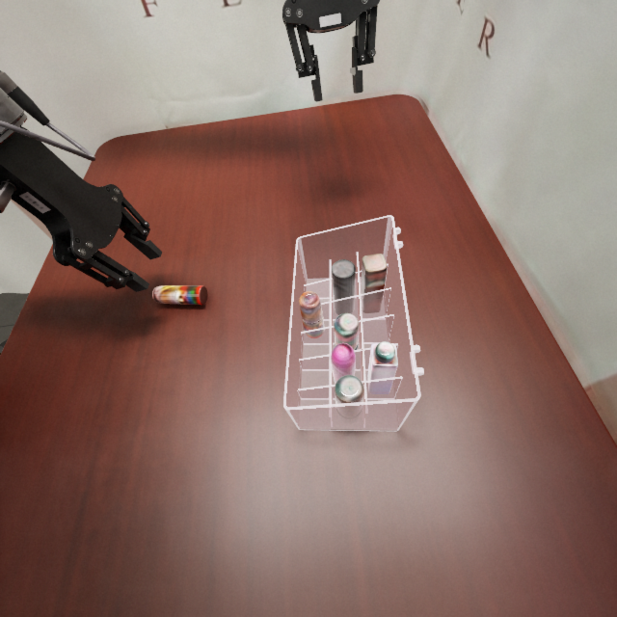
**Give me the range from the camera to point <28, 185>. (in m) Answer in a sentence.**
The z-distance from the camera to point <28, 185> is 0.242 meters.

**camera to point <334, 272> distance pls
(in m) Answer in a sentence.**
Point <334, 272> lies at roughly 0.303 meters from the camera.

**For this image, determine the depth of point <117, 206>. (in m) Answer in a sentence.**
Point <117, 206> lies at roughly 0.313 meters from the camera.

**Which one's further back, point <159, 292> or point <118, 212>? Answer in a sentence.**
Of point <159, 292> and point <118, 212>, the camera is farther from point <159, 292>.

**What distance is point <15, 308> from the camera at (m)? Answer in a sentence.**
The camera sees point <15, 308> at a depth of 1.410 meters.

